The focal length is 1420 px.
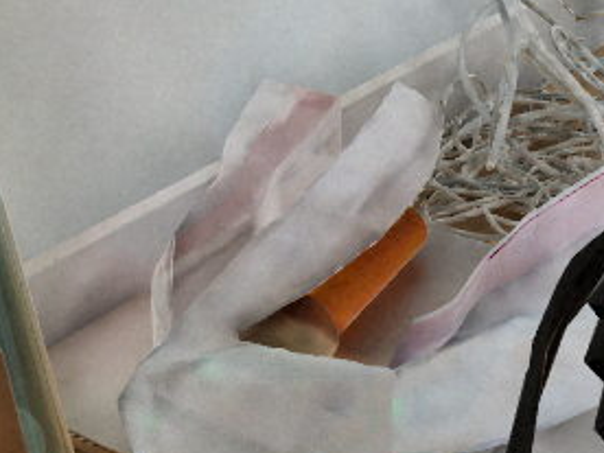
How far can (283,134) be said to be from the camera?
0.698 metres

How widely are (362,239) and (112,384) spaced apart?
0.413ft

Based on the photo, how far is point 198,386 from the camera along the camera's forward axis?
55.5cm

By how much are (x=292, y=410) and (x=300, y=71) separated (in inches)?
11.35

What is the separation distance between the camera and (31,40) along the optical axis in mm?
644

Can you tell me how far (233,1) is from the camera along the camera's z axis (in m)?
0.731

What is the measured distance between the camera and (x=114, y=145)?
0.693 m

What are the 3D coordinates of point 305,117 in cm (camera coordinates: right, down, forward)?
(0.2, -5.5, 70.7)

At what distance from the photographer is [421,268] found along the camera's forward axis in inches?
26.76

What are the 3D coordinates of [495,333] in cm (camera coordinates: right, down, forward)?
(7.4, 4.1, 53.9)

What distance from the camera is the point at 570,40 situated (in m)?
0.811

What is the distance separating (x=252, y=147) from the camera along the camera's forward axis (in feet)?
2.263

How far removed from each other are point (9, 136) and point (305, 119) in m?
0.147

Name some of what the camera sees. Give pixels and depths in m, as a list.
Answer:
- tangled white cables (456, 184): 0.785 m
- long whitish strip (287, 416): 0.538 m
